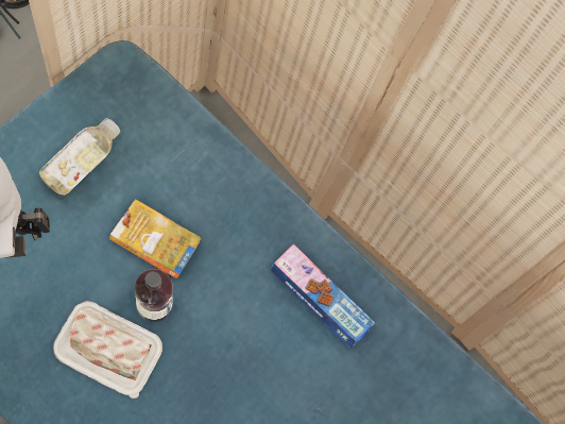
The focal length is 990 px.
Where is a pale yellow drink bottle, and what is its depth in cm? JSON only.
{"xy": [88, 139], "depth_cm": 190.4}
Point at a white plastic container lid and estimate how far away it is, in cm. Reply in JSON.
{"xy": [124, 383], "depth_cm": 181.7}
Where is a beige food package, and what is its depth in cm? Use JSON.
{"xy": [124, 346], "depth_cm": 182.3}
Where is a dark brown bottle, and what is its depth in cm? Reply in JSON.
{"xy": [153, 309], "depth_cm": 176.3}
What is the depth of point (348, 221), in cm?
263.6
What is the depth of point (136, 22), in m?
2.154
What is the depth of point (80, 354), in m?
1.823
